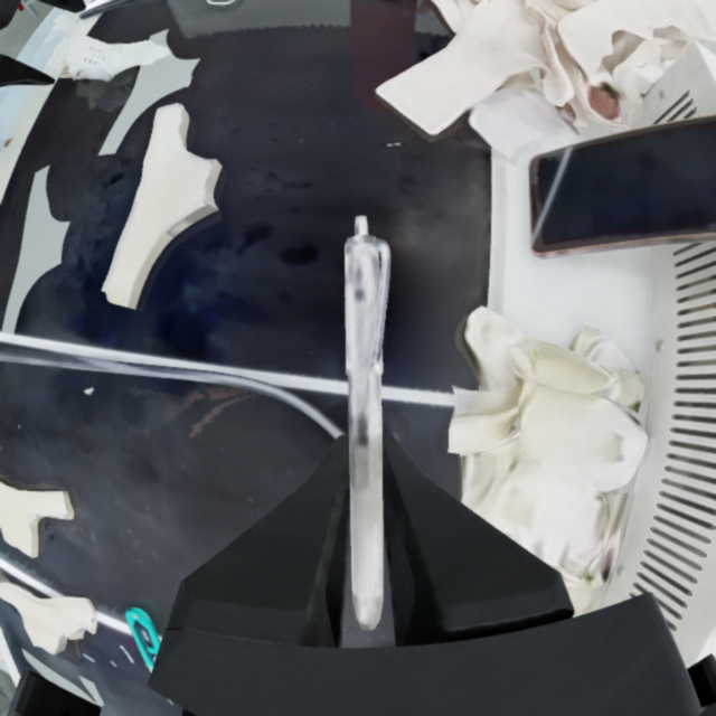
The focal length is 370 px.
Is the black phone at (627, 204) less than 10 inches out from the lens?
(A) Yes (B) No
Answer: A
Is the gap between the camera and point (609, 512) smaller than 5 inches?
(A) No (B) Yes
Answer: A
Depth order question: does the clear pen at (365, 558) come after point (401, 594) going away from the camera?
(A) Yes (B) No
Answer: A
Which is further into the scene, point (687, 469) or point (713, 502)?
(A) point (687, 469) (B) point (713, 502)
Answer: A
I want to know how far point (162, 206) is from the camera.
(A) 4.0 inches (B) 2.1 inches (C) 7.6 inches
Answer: C
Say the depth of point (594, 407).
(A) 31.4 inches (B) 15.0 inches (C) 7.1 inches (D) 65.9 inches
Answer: C
